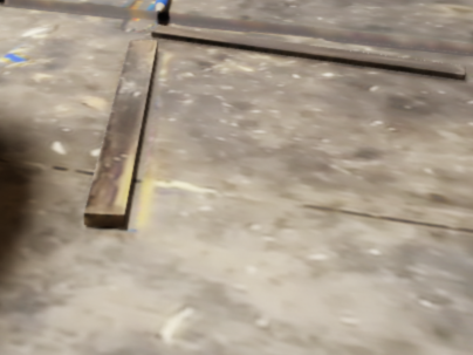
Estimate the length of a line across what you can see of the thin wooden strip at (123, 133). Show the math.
Physical size ~ 1.7 cm
Edges: (105, 130), (141, 136)
Size in the image = sqrt((141 - 105)**2 + (136 - 130)**2) = 36 px
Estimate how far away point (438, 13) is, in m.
0.550
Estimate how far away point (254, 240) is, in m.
0.341
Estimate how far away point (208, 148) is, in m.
0.406
